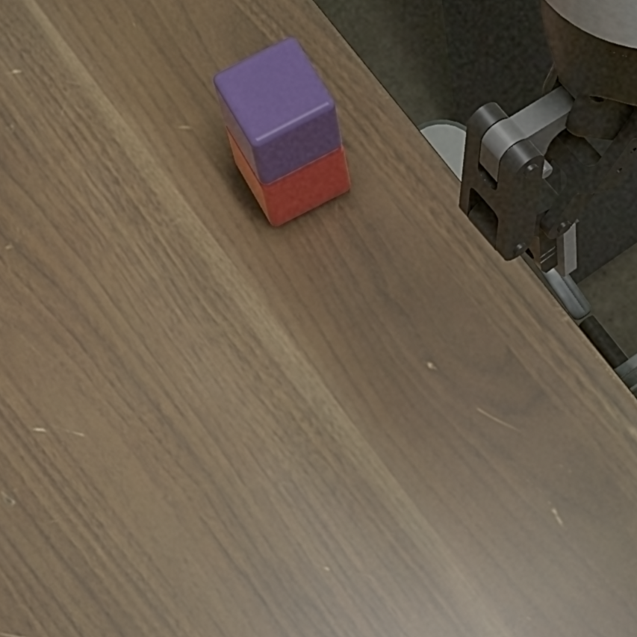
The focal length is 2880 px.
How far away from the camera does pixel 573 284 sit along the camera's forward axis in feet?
6.028

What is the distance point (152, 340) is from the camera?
1316 mm

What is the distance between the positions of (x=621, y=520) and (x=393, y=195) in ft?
0.626

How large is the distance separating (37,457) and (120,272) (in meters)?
0.097

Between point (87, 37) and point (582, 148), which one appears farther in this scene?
point (87, 37)

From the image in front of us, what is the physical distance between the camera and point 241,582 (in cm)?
126.4

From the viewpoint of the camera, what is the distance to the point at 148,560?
1.273 meters

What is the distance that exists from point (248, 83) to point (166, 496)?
0.187 m

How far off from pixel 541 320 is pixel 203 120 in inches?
7.53

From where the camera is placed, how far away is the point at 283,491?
1.280 metres

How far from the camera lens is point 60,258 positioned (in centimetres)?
133.8

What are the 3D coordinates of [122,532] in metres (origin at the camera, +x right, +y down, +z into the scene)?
(-0.087, 0.095, 1.279)

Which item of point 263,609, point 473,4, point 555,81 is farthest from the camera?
point 473,4

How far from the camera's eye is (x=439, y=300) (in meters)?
1.311

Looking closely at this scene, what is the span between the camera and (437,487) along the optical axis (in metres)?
1.274

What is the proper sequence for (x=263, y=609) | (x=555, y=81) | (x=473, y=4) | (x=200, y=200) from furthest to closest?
(x=473, y=4)
(x=200, y=200)
(x=263, y=609)
(x=555, y=81)

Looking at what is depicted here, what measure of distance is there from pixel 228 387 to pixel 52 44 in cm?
20.2

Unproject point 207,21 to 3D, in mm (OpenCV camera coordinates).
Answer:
(-53, -143, 1384)

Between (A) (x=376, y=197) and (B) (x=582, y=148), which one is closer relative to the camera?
(B) (x=582, y=148)

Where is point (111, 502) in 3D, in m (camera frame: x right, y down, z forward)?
(-0.092, 0.082, 1.286)

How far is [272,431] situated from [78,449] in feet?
0.288

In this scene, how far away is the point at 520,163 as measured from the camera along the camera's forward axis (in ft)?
2.896

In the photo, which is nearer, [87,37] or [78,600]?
[78,600]
